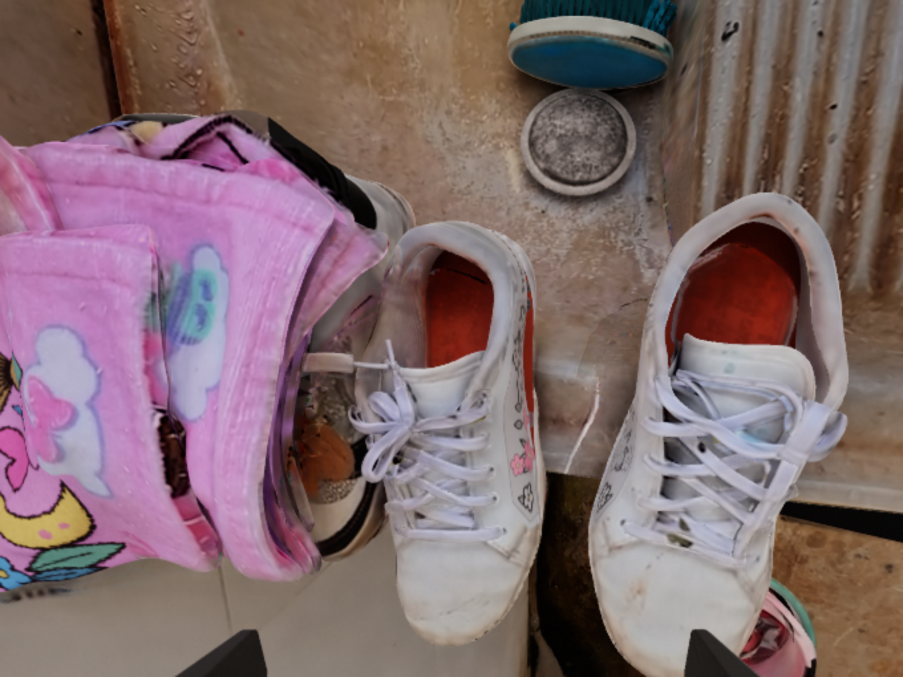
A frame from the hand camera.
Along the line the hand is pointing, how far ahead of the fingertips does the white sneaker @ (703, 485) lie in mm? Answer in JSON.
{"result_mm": 90}

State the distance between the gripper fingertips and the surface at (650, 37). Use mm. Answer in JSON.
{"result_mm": 434}

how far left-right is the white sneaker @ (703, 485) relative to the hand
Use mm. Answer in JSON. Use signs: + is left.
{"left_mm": -83}

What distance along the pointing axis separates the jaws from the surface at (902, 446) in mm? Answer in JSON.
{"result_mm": 130}

